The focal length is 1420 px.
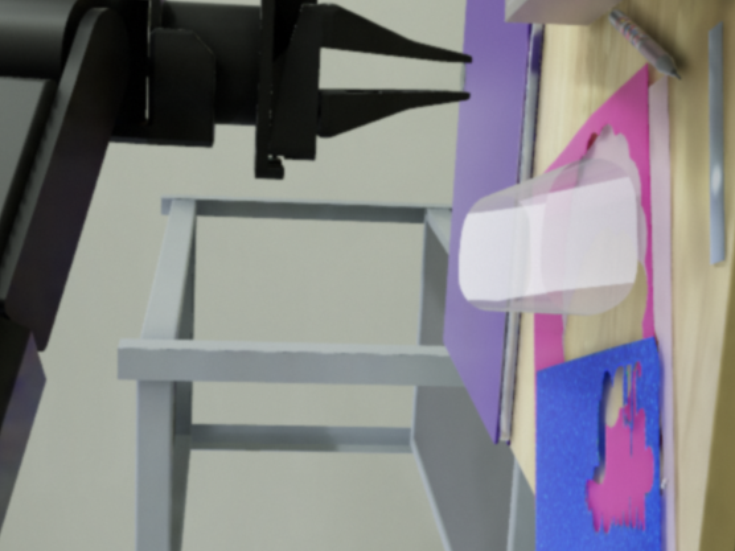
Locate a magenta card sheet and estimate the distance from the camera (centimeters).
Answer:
(621, 109), 84.0 centimeters

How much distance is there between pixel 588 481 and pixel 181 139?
0.39 meters

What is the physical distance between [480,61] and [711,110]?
1.987 feet

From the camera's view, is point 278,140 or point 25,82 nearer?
point 25,82

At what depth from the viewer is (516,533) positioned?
1633 millimetres

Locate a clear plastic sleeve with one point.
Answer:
(573, 242)

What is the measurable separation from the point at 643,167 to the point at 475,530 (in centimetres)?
116.6

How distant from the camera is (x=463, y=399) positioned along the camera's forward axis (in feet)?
6.62

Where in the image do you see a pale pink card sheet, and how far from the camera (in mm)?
(655,120), 783 mm

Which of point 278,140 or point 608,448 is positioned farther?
point 608,448

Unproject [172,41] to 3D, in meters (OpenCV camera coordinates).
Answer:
(-0.087, -0.105, 0.637)

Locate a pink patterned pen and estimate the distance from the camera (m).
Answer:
(632, 29), 0.809 m

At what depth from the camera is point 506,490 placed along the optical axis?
66.52 inches

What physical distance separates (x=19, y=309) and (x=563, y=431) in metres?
0.50

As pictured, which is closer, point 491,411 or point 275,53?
point 275,53

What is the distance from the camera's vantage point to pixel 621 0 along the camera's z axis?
0.86 m

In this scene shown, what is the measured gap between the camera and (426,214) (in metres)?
2.43

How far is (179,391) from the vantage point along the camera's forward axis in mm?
2468

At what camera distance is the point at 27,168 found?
556 millimetres

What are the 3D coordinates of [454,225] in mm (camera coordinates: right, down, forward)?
(86, -50, 1405)

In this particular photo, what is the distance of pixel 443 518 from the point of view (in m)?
2.17

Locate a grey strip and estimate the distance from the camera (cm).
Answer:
(715,149), 68.2 cm
